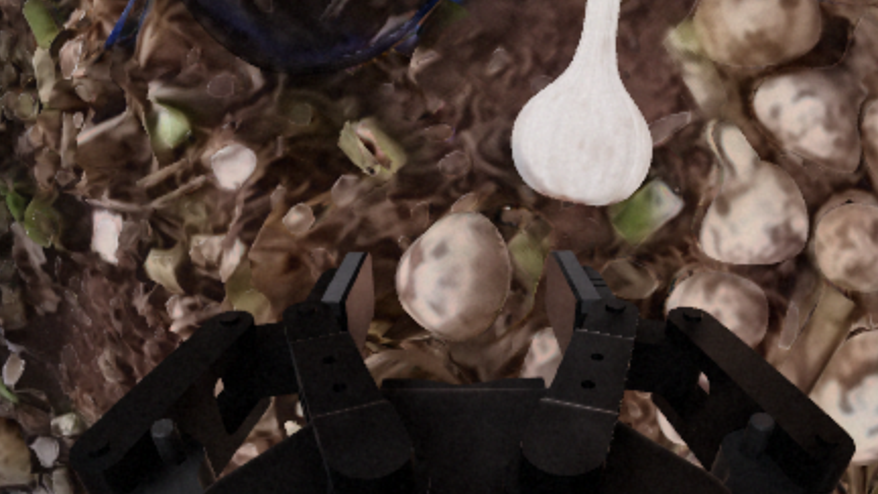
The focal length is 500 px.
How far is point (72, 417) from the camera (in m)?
0.232
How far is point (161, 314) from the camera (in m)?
0.210
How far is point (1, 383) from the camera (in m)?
0.214
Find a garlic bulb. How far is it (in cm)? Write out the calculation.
Position in the image: (472, 269)
Opposite edges: (415, 321), (500, 235)
Apparent size = √((500 - 415)² + (321 - 235)²) = 121 px
True size ≈ 4.0 cm
Depth = focal length × true size / apparent size = 500 × 4.0 / 121 = 16.5 cm
